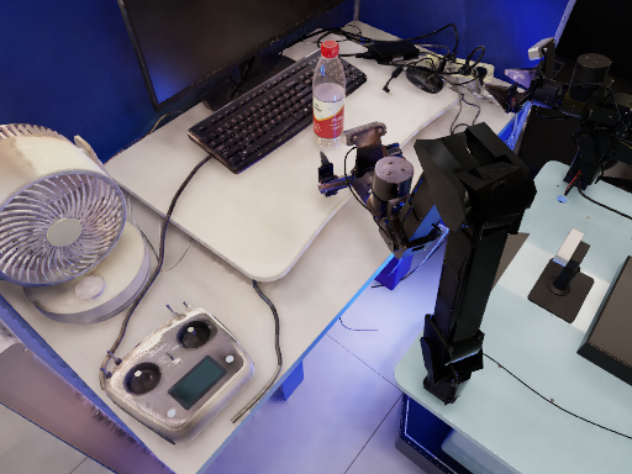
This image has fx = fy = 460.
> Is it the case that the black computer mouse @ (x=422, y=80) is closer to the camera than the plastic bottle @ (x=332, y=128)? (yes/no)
no
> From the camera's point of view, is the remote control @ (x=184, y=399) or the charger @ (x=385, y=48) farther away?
The charger lies farther out.
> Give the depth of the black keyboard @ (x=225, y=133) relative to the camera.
Estimated at 982 mm.
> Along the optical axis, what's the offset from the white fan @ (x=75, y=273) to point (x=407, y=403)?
The gap is 556 mm.
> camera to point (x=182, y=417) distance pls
It's about 658 mm away.
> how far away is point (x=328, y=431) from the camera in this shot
It's about 1394 mm away.
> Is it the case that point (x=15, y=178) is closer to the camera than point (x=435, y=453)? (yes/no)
yes
